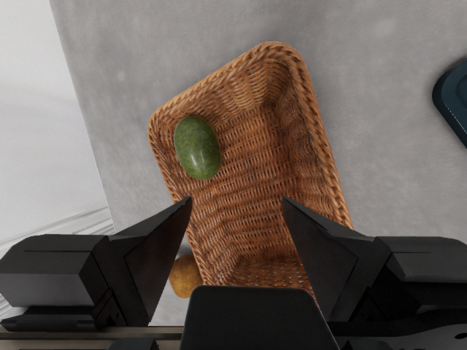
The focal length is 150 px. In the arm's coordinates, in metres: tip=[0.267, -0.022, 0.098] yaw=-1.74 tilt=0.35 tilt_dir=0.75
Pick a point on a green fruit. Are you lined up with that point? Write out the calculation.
Green fruit: pixel (198, 164)
Where the gripper would land: (254, 179)
Offset right in the picture ≈ -0.061 m
Offset up in the picture ≈ 0.026 m
Picture right, in the arm's axes = (cos(yaw), sin(yaw)) = (cos(-1.74), sin(-1.74)) = (-0.168, -0.986)
Picture up, in the arm's axes = (-sin(yaw), cos(yaw)) = (0.986, -0.168)
Move = offset right · picture right + offset up · picture up = -0.061 · (-0.168, -0.986) + 0.026 · (0.986, -0.168) = (0.036, 0.056) m
Goal = tip + move = (0.267, -0.022) + (0.036, 0.056) = (0.303, 0.034) m
Distance to move = √(0.036² + 0.056²) = 0.067 m
Lined up (within 0.02 m)? 0.067 ≥ 0.02, so no
